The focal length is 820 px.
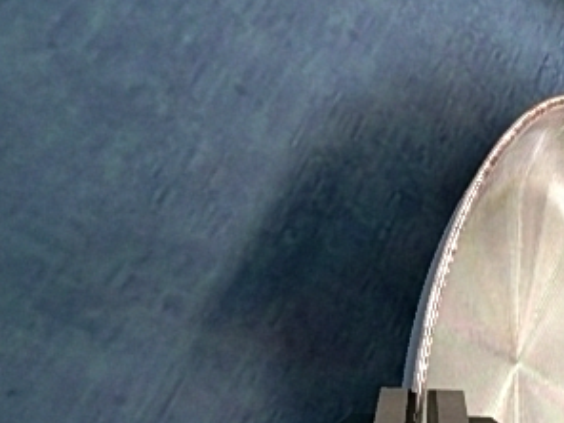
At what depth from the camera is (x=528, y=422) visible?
0.215m

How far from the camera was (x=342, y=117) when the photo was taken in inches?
7.83

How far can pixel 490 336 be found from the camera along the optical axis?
195mm

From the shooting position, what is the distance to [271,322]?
19.7 centimetres

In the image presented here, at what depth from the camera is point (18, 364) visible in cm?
17.2

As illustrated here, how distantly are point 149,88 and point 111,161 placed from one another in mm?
17

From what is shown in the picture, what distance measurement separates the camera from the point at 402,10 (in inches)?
8.00

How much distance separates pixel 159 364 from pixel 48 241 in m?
0.036

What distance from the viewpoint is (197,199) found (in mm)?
185

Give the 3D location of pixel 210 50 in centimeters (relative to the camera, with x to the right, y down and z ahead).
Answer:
(-1.5, -3.5, 18.1)

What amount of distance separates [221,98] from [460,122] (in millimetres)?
69

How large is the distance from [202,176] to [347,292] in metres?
0.049

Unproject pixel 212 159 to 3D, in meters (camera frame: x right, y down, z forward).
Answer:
(-0.015, -0.012, 0.185)

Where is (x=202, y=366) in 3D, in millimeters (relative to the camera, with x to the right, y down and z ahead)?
(-17, 35, 191)

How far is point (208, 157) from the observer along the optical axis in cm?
18.4

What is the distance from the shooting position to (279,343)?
0.199m
